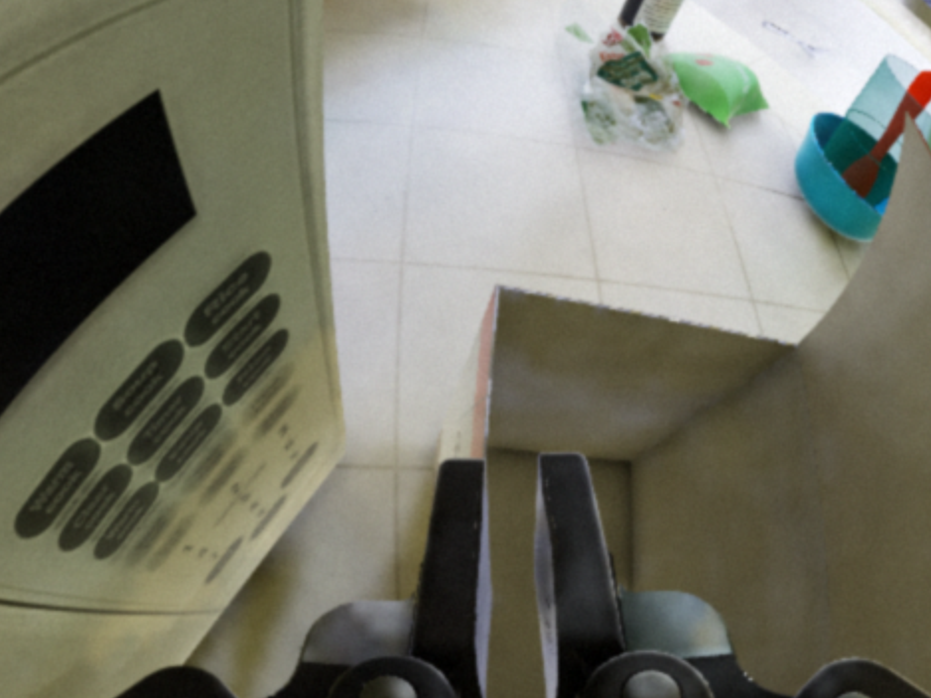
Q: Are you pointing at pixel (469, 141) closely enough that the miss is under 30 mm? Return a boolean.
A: False
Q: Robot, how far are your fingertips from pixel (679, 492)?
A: 148 mm, roughly.
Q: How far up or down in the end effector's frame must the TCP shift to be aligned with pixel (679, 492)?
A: Shift 79 mm down.
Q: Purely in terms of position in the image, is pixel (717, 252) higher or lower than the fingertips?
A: Pixel (717, 252) is higher in the image.
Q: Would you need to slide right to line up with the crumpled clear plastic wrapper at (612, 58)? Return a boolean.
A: True
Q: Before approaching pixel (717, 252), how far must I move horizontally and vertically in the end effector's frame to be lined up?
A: Shift 130 mm right and 21 mm down.
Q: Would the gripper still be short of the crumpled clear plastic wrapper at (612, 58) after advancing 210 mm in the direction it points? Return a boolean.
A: True
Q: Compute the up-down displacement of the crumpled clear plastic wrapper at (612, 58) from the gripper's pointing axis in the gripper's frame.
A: Just 106 mm up.
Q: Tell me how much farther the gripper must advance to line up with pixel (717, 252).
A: Pixel (717, 252) is 280 mm ahead.
